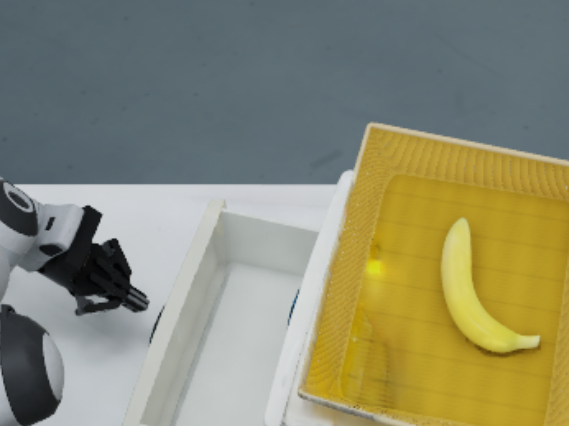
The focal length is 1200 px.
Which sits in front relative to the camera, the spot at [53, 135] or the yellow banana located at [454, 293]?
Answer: The yellow banana located at [454, 293] is closer.
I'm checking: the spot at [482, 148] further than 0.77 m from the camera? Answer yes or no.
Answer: Yes
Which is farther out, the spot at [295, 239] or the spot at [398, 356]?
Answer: I think the spot at [295, 239].
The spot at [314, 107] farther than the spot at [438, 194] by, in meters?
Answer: Roughly 1.50 m.
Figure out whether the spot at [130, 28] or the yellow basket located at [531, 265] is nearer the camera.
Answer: Looks like the yellow basket located at [531, 265].
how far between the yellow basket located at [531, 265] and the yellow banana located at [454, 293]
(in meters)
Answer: They're about 0.13 m apart.
